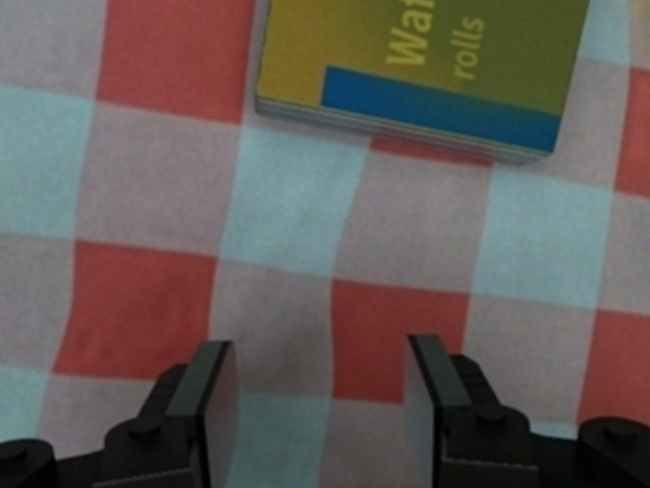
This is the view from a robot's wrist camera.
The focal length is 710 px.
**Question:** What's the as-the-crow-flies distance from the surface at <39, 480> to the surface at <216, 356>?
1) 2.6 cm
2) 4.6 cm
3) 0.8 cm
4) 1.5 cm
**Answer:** 2

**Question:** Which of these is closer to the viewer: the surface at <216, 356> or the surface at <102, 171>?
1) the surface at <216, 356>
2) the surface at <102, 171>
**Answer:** 1

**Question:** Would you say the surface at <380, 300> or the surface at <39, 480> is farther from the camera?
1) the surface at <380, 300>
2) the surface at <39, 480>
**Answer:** 1

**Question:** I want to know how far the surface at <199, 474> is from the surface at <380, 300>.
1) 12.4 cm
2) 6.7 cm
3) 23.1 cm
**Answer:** 1

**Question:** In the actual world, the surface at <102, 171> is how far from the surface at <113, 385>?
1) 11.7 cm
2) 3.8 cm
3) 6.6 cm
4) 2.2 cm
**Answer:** 3

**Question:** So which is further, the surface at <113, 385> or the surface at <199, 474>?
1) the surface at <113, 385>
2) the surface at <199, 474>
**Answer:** 1

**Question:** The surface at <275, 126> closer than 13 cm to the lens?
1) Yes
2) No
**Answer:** 2

